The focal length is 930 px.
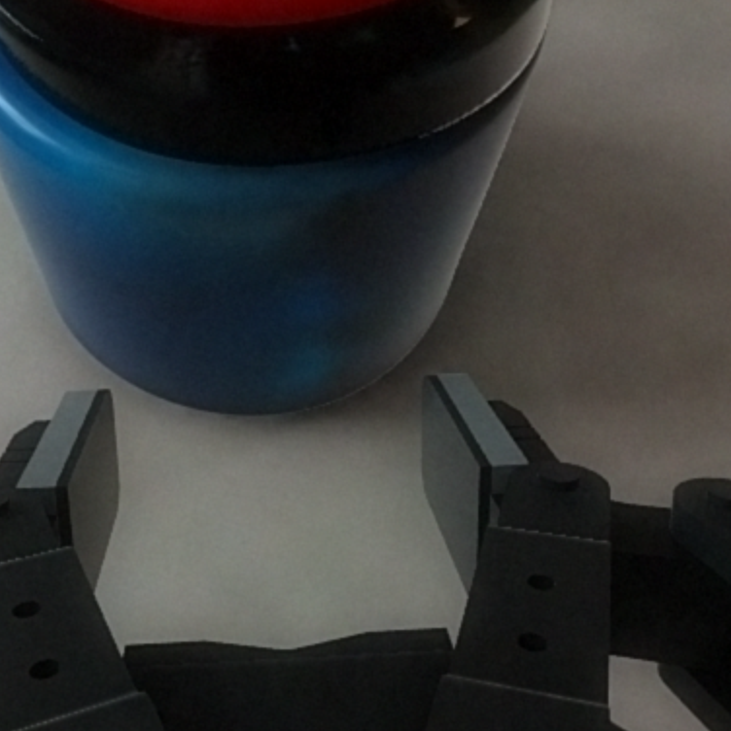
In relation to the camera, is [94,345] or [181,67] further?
[94,345]

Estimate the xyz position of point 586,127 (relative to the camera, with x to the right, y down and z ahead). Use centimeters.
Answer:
(6.1, -6.6, 25.9)

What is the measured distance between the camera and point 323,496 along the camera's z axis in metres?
0.207

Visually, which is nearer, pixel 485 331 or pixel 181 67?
pixel 181 67

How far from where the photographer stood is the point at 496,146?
0.545ft

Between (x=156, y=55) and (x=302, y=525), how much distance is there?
0.112 metres

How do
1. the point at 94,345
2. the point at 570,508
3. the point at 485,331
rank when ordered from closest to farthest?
the point at 570,508 < the point at 94,345 < the point at 485,331

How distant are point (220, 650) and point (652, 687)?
0.133 m

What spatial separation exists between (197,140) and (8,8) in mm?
33

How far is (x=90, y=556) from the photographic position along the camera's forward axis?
132mm

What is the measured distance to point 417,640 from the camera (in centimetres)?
9.2

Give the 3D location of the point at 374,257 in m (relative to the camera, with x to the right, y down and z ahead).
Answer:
(0.001, -0.019, 0.164)

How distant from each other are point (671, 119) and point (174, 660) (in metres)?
0.224

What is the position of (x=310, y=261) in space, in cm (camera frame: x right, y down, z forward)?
(-0.9, -1.8, 15.6)

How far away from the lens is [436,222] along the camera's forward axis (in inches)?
6.61

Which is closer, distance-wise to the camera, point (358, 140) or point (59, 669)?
point (59, 669)

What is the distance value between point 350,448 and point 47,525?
111 mm

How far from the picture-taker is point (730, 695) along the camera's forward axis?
11.2cm

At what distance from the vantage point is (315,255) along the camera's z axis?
15.5 cm

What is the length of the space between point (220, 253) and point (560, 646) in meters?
0.090

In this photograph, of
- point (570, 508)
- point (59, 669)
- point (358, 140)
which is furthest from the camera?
point (358, 140)

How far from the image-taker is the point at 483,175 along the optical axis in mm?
171

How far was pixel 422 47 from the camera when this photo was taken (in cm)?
12.9
